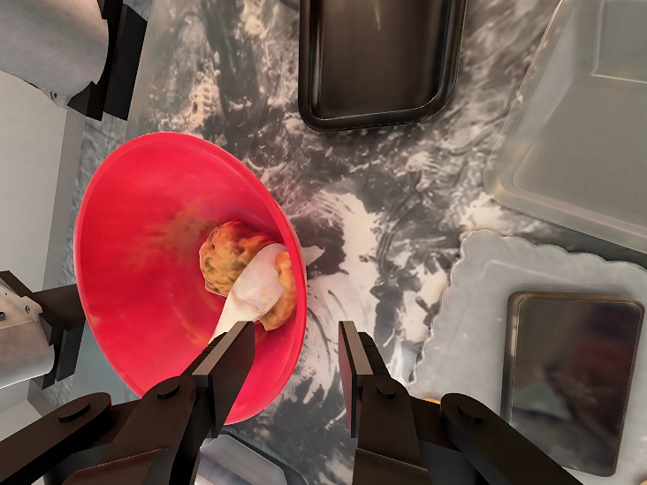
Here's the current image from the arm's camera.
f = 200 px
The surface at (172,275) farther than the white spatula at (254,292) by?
65 mm

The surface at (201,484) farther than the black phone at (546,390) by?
46 mm

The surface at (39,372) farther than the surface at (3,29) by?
168 mm

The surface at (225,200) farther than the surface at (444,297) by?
43 mm

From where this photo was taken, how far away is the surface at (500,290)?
182 mm

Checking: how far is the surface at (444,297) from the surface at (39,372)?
723 mm

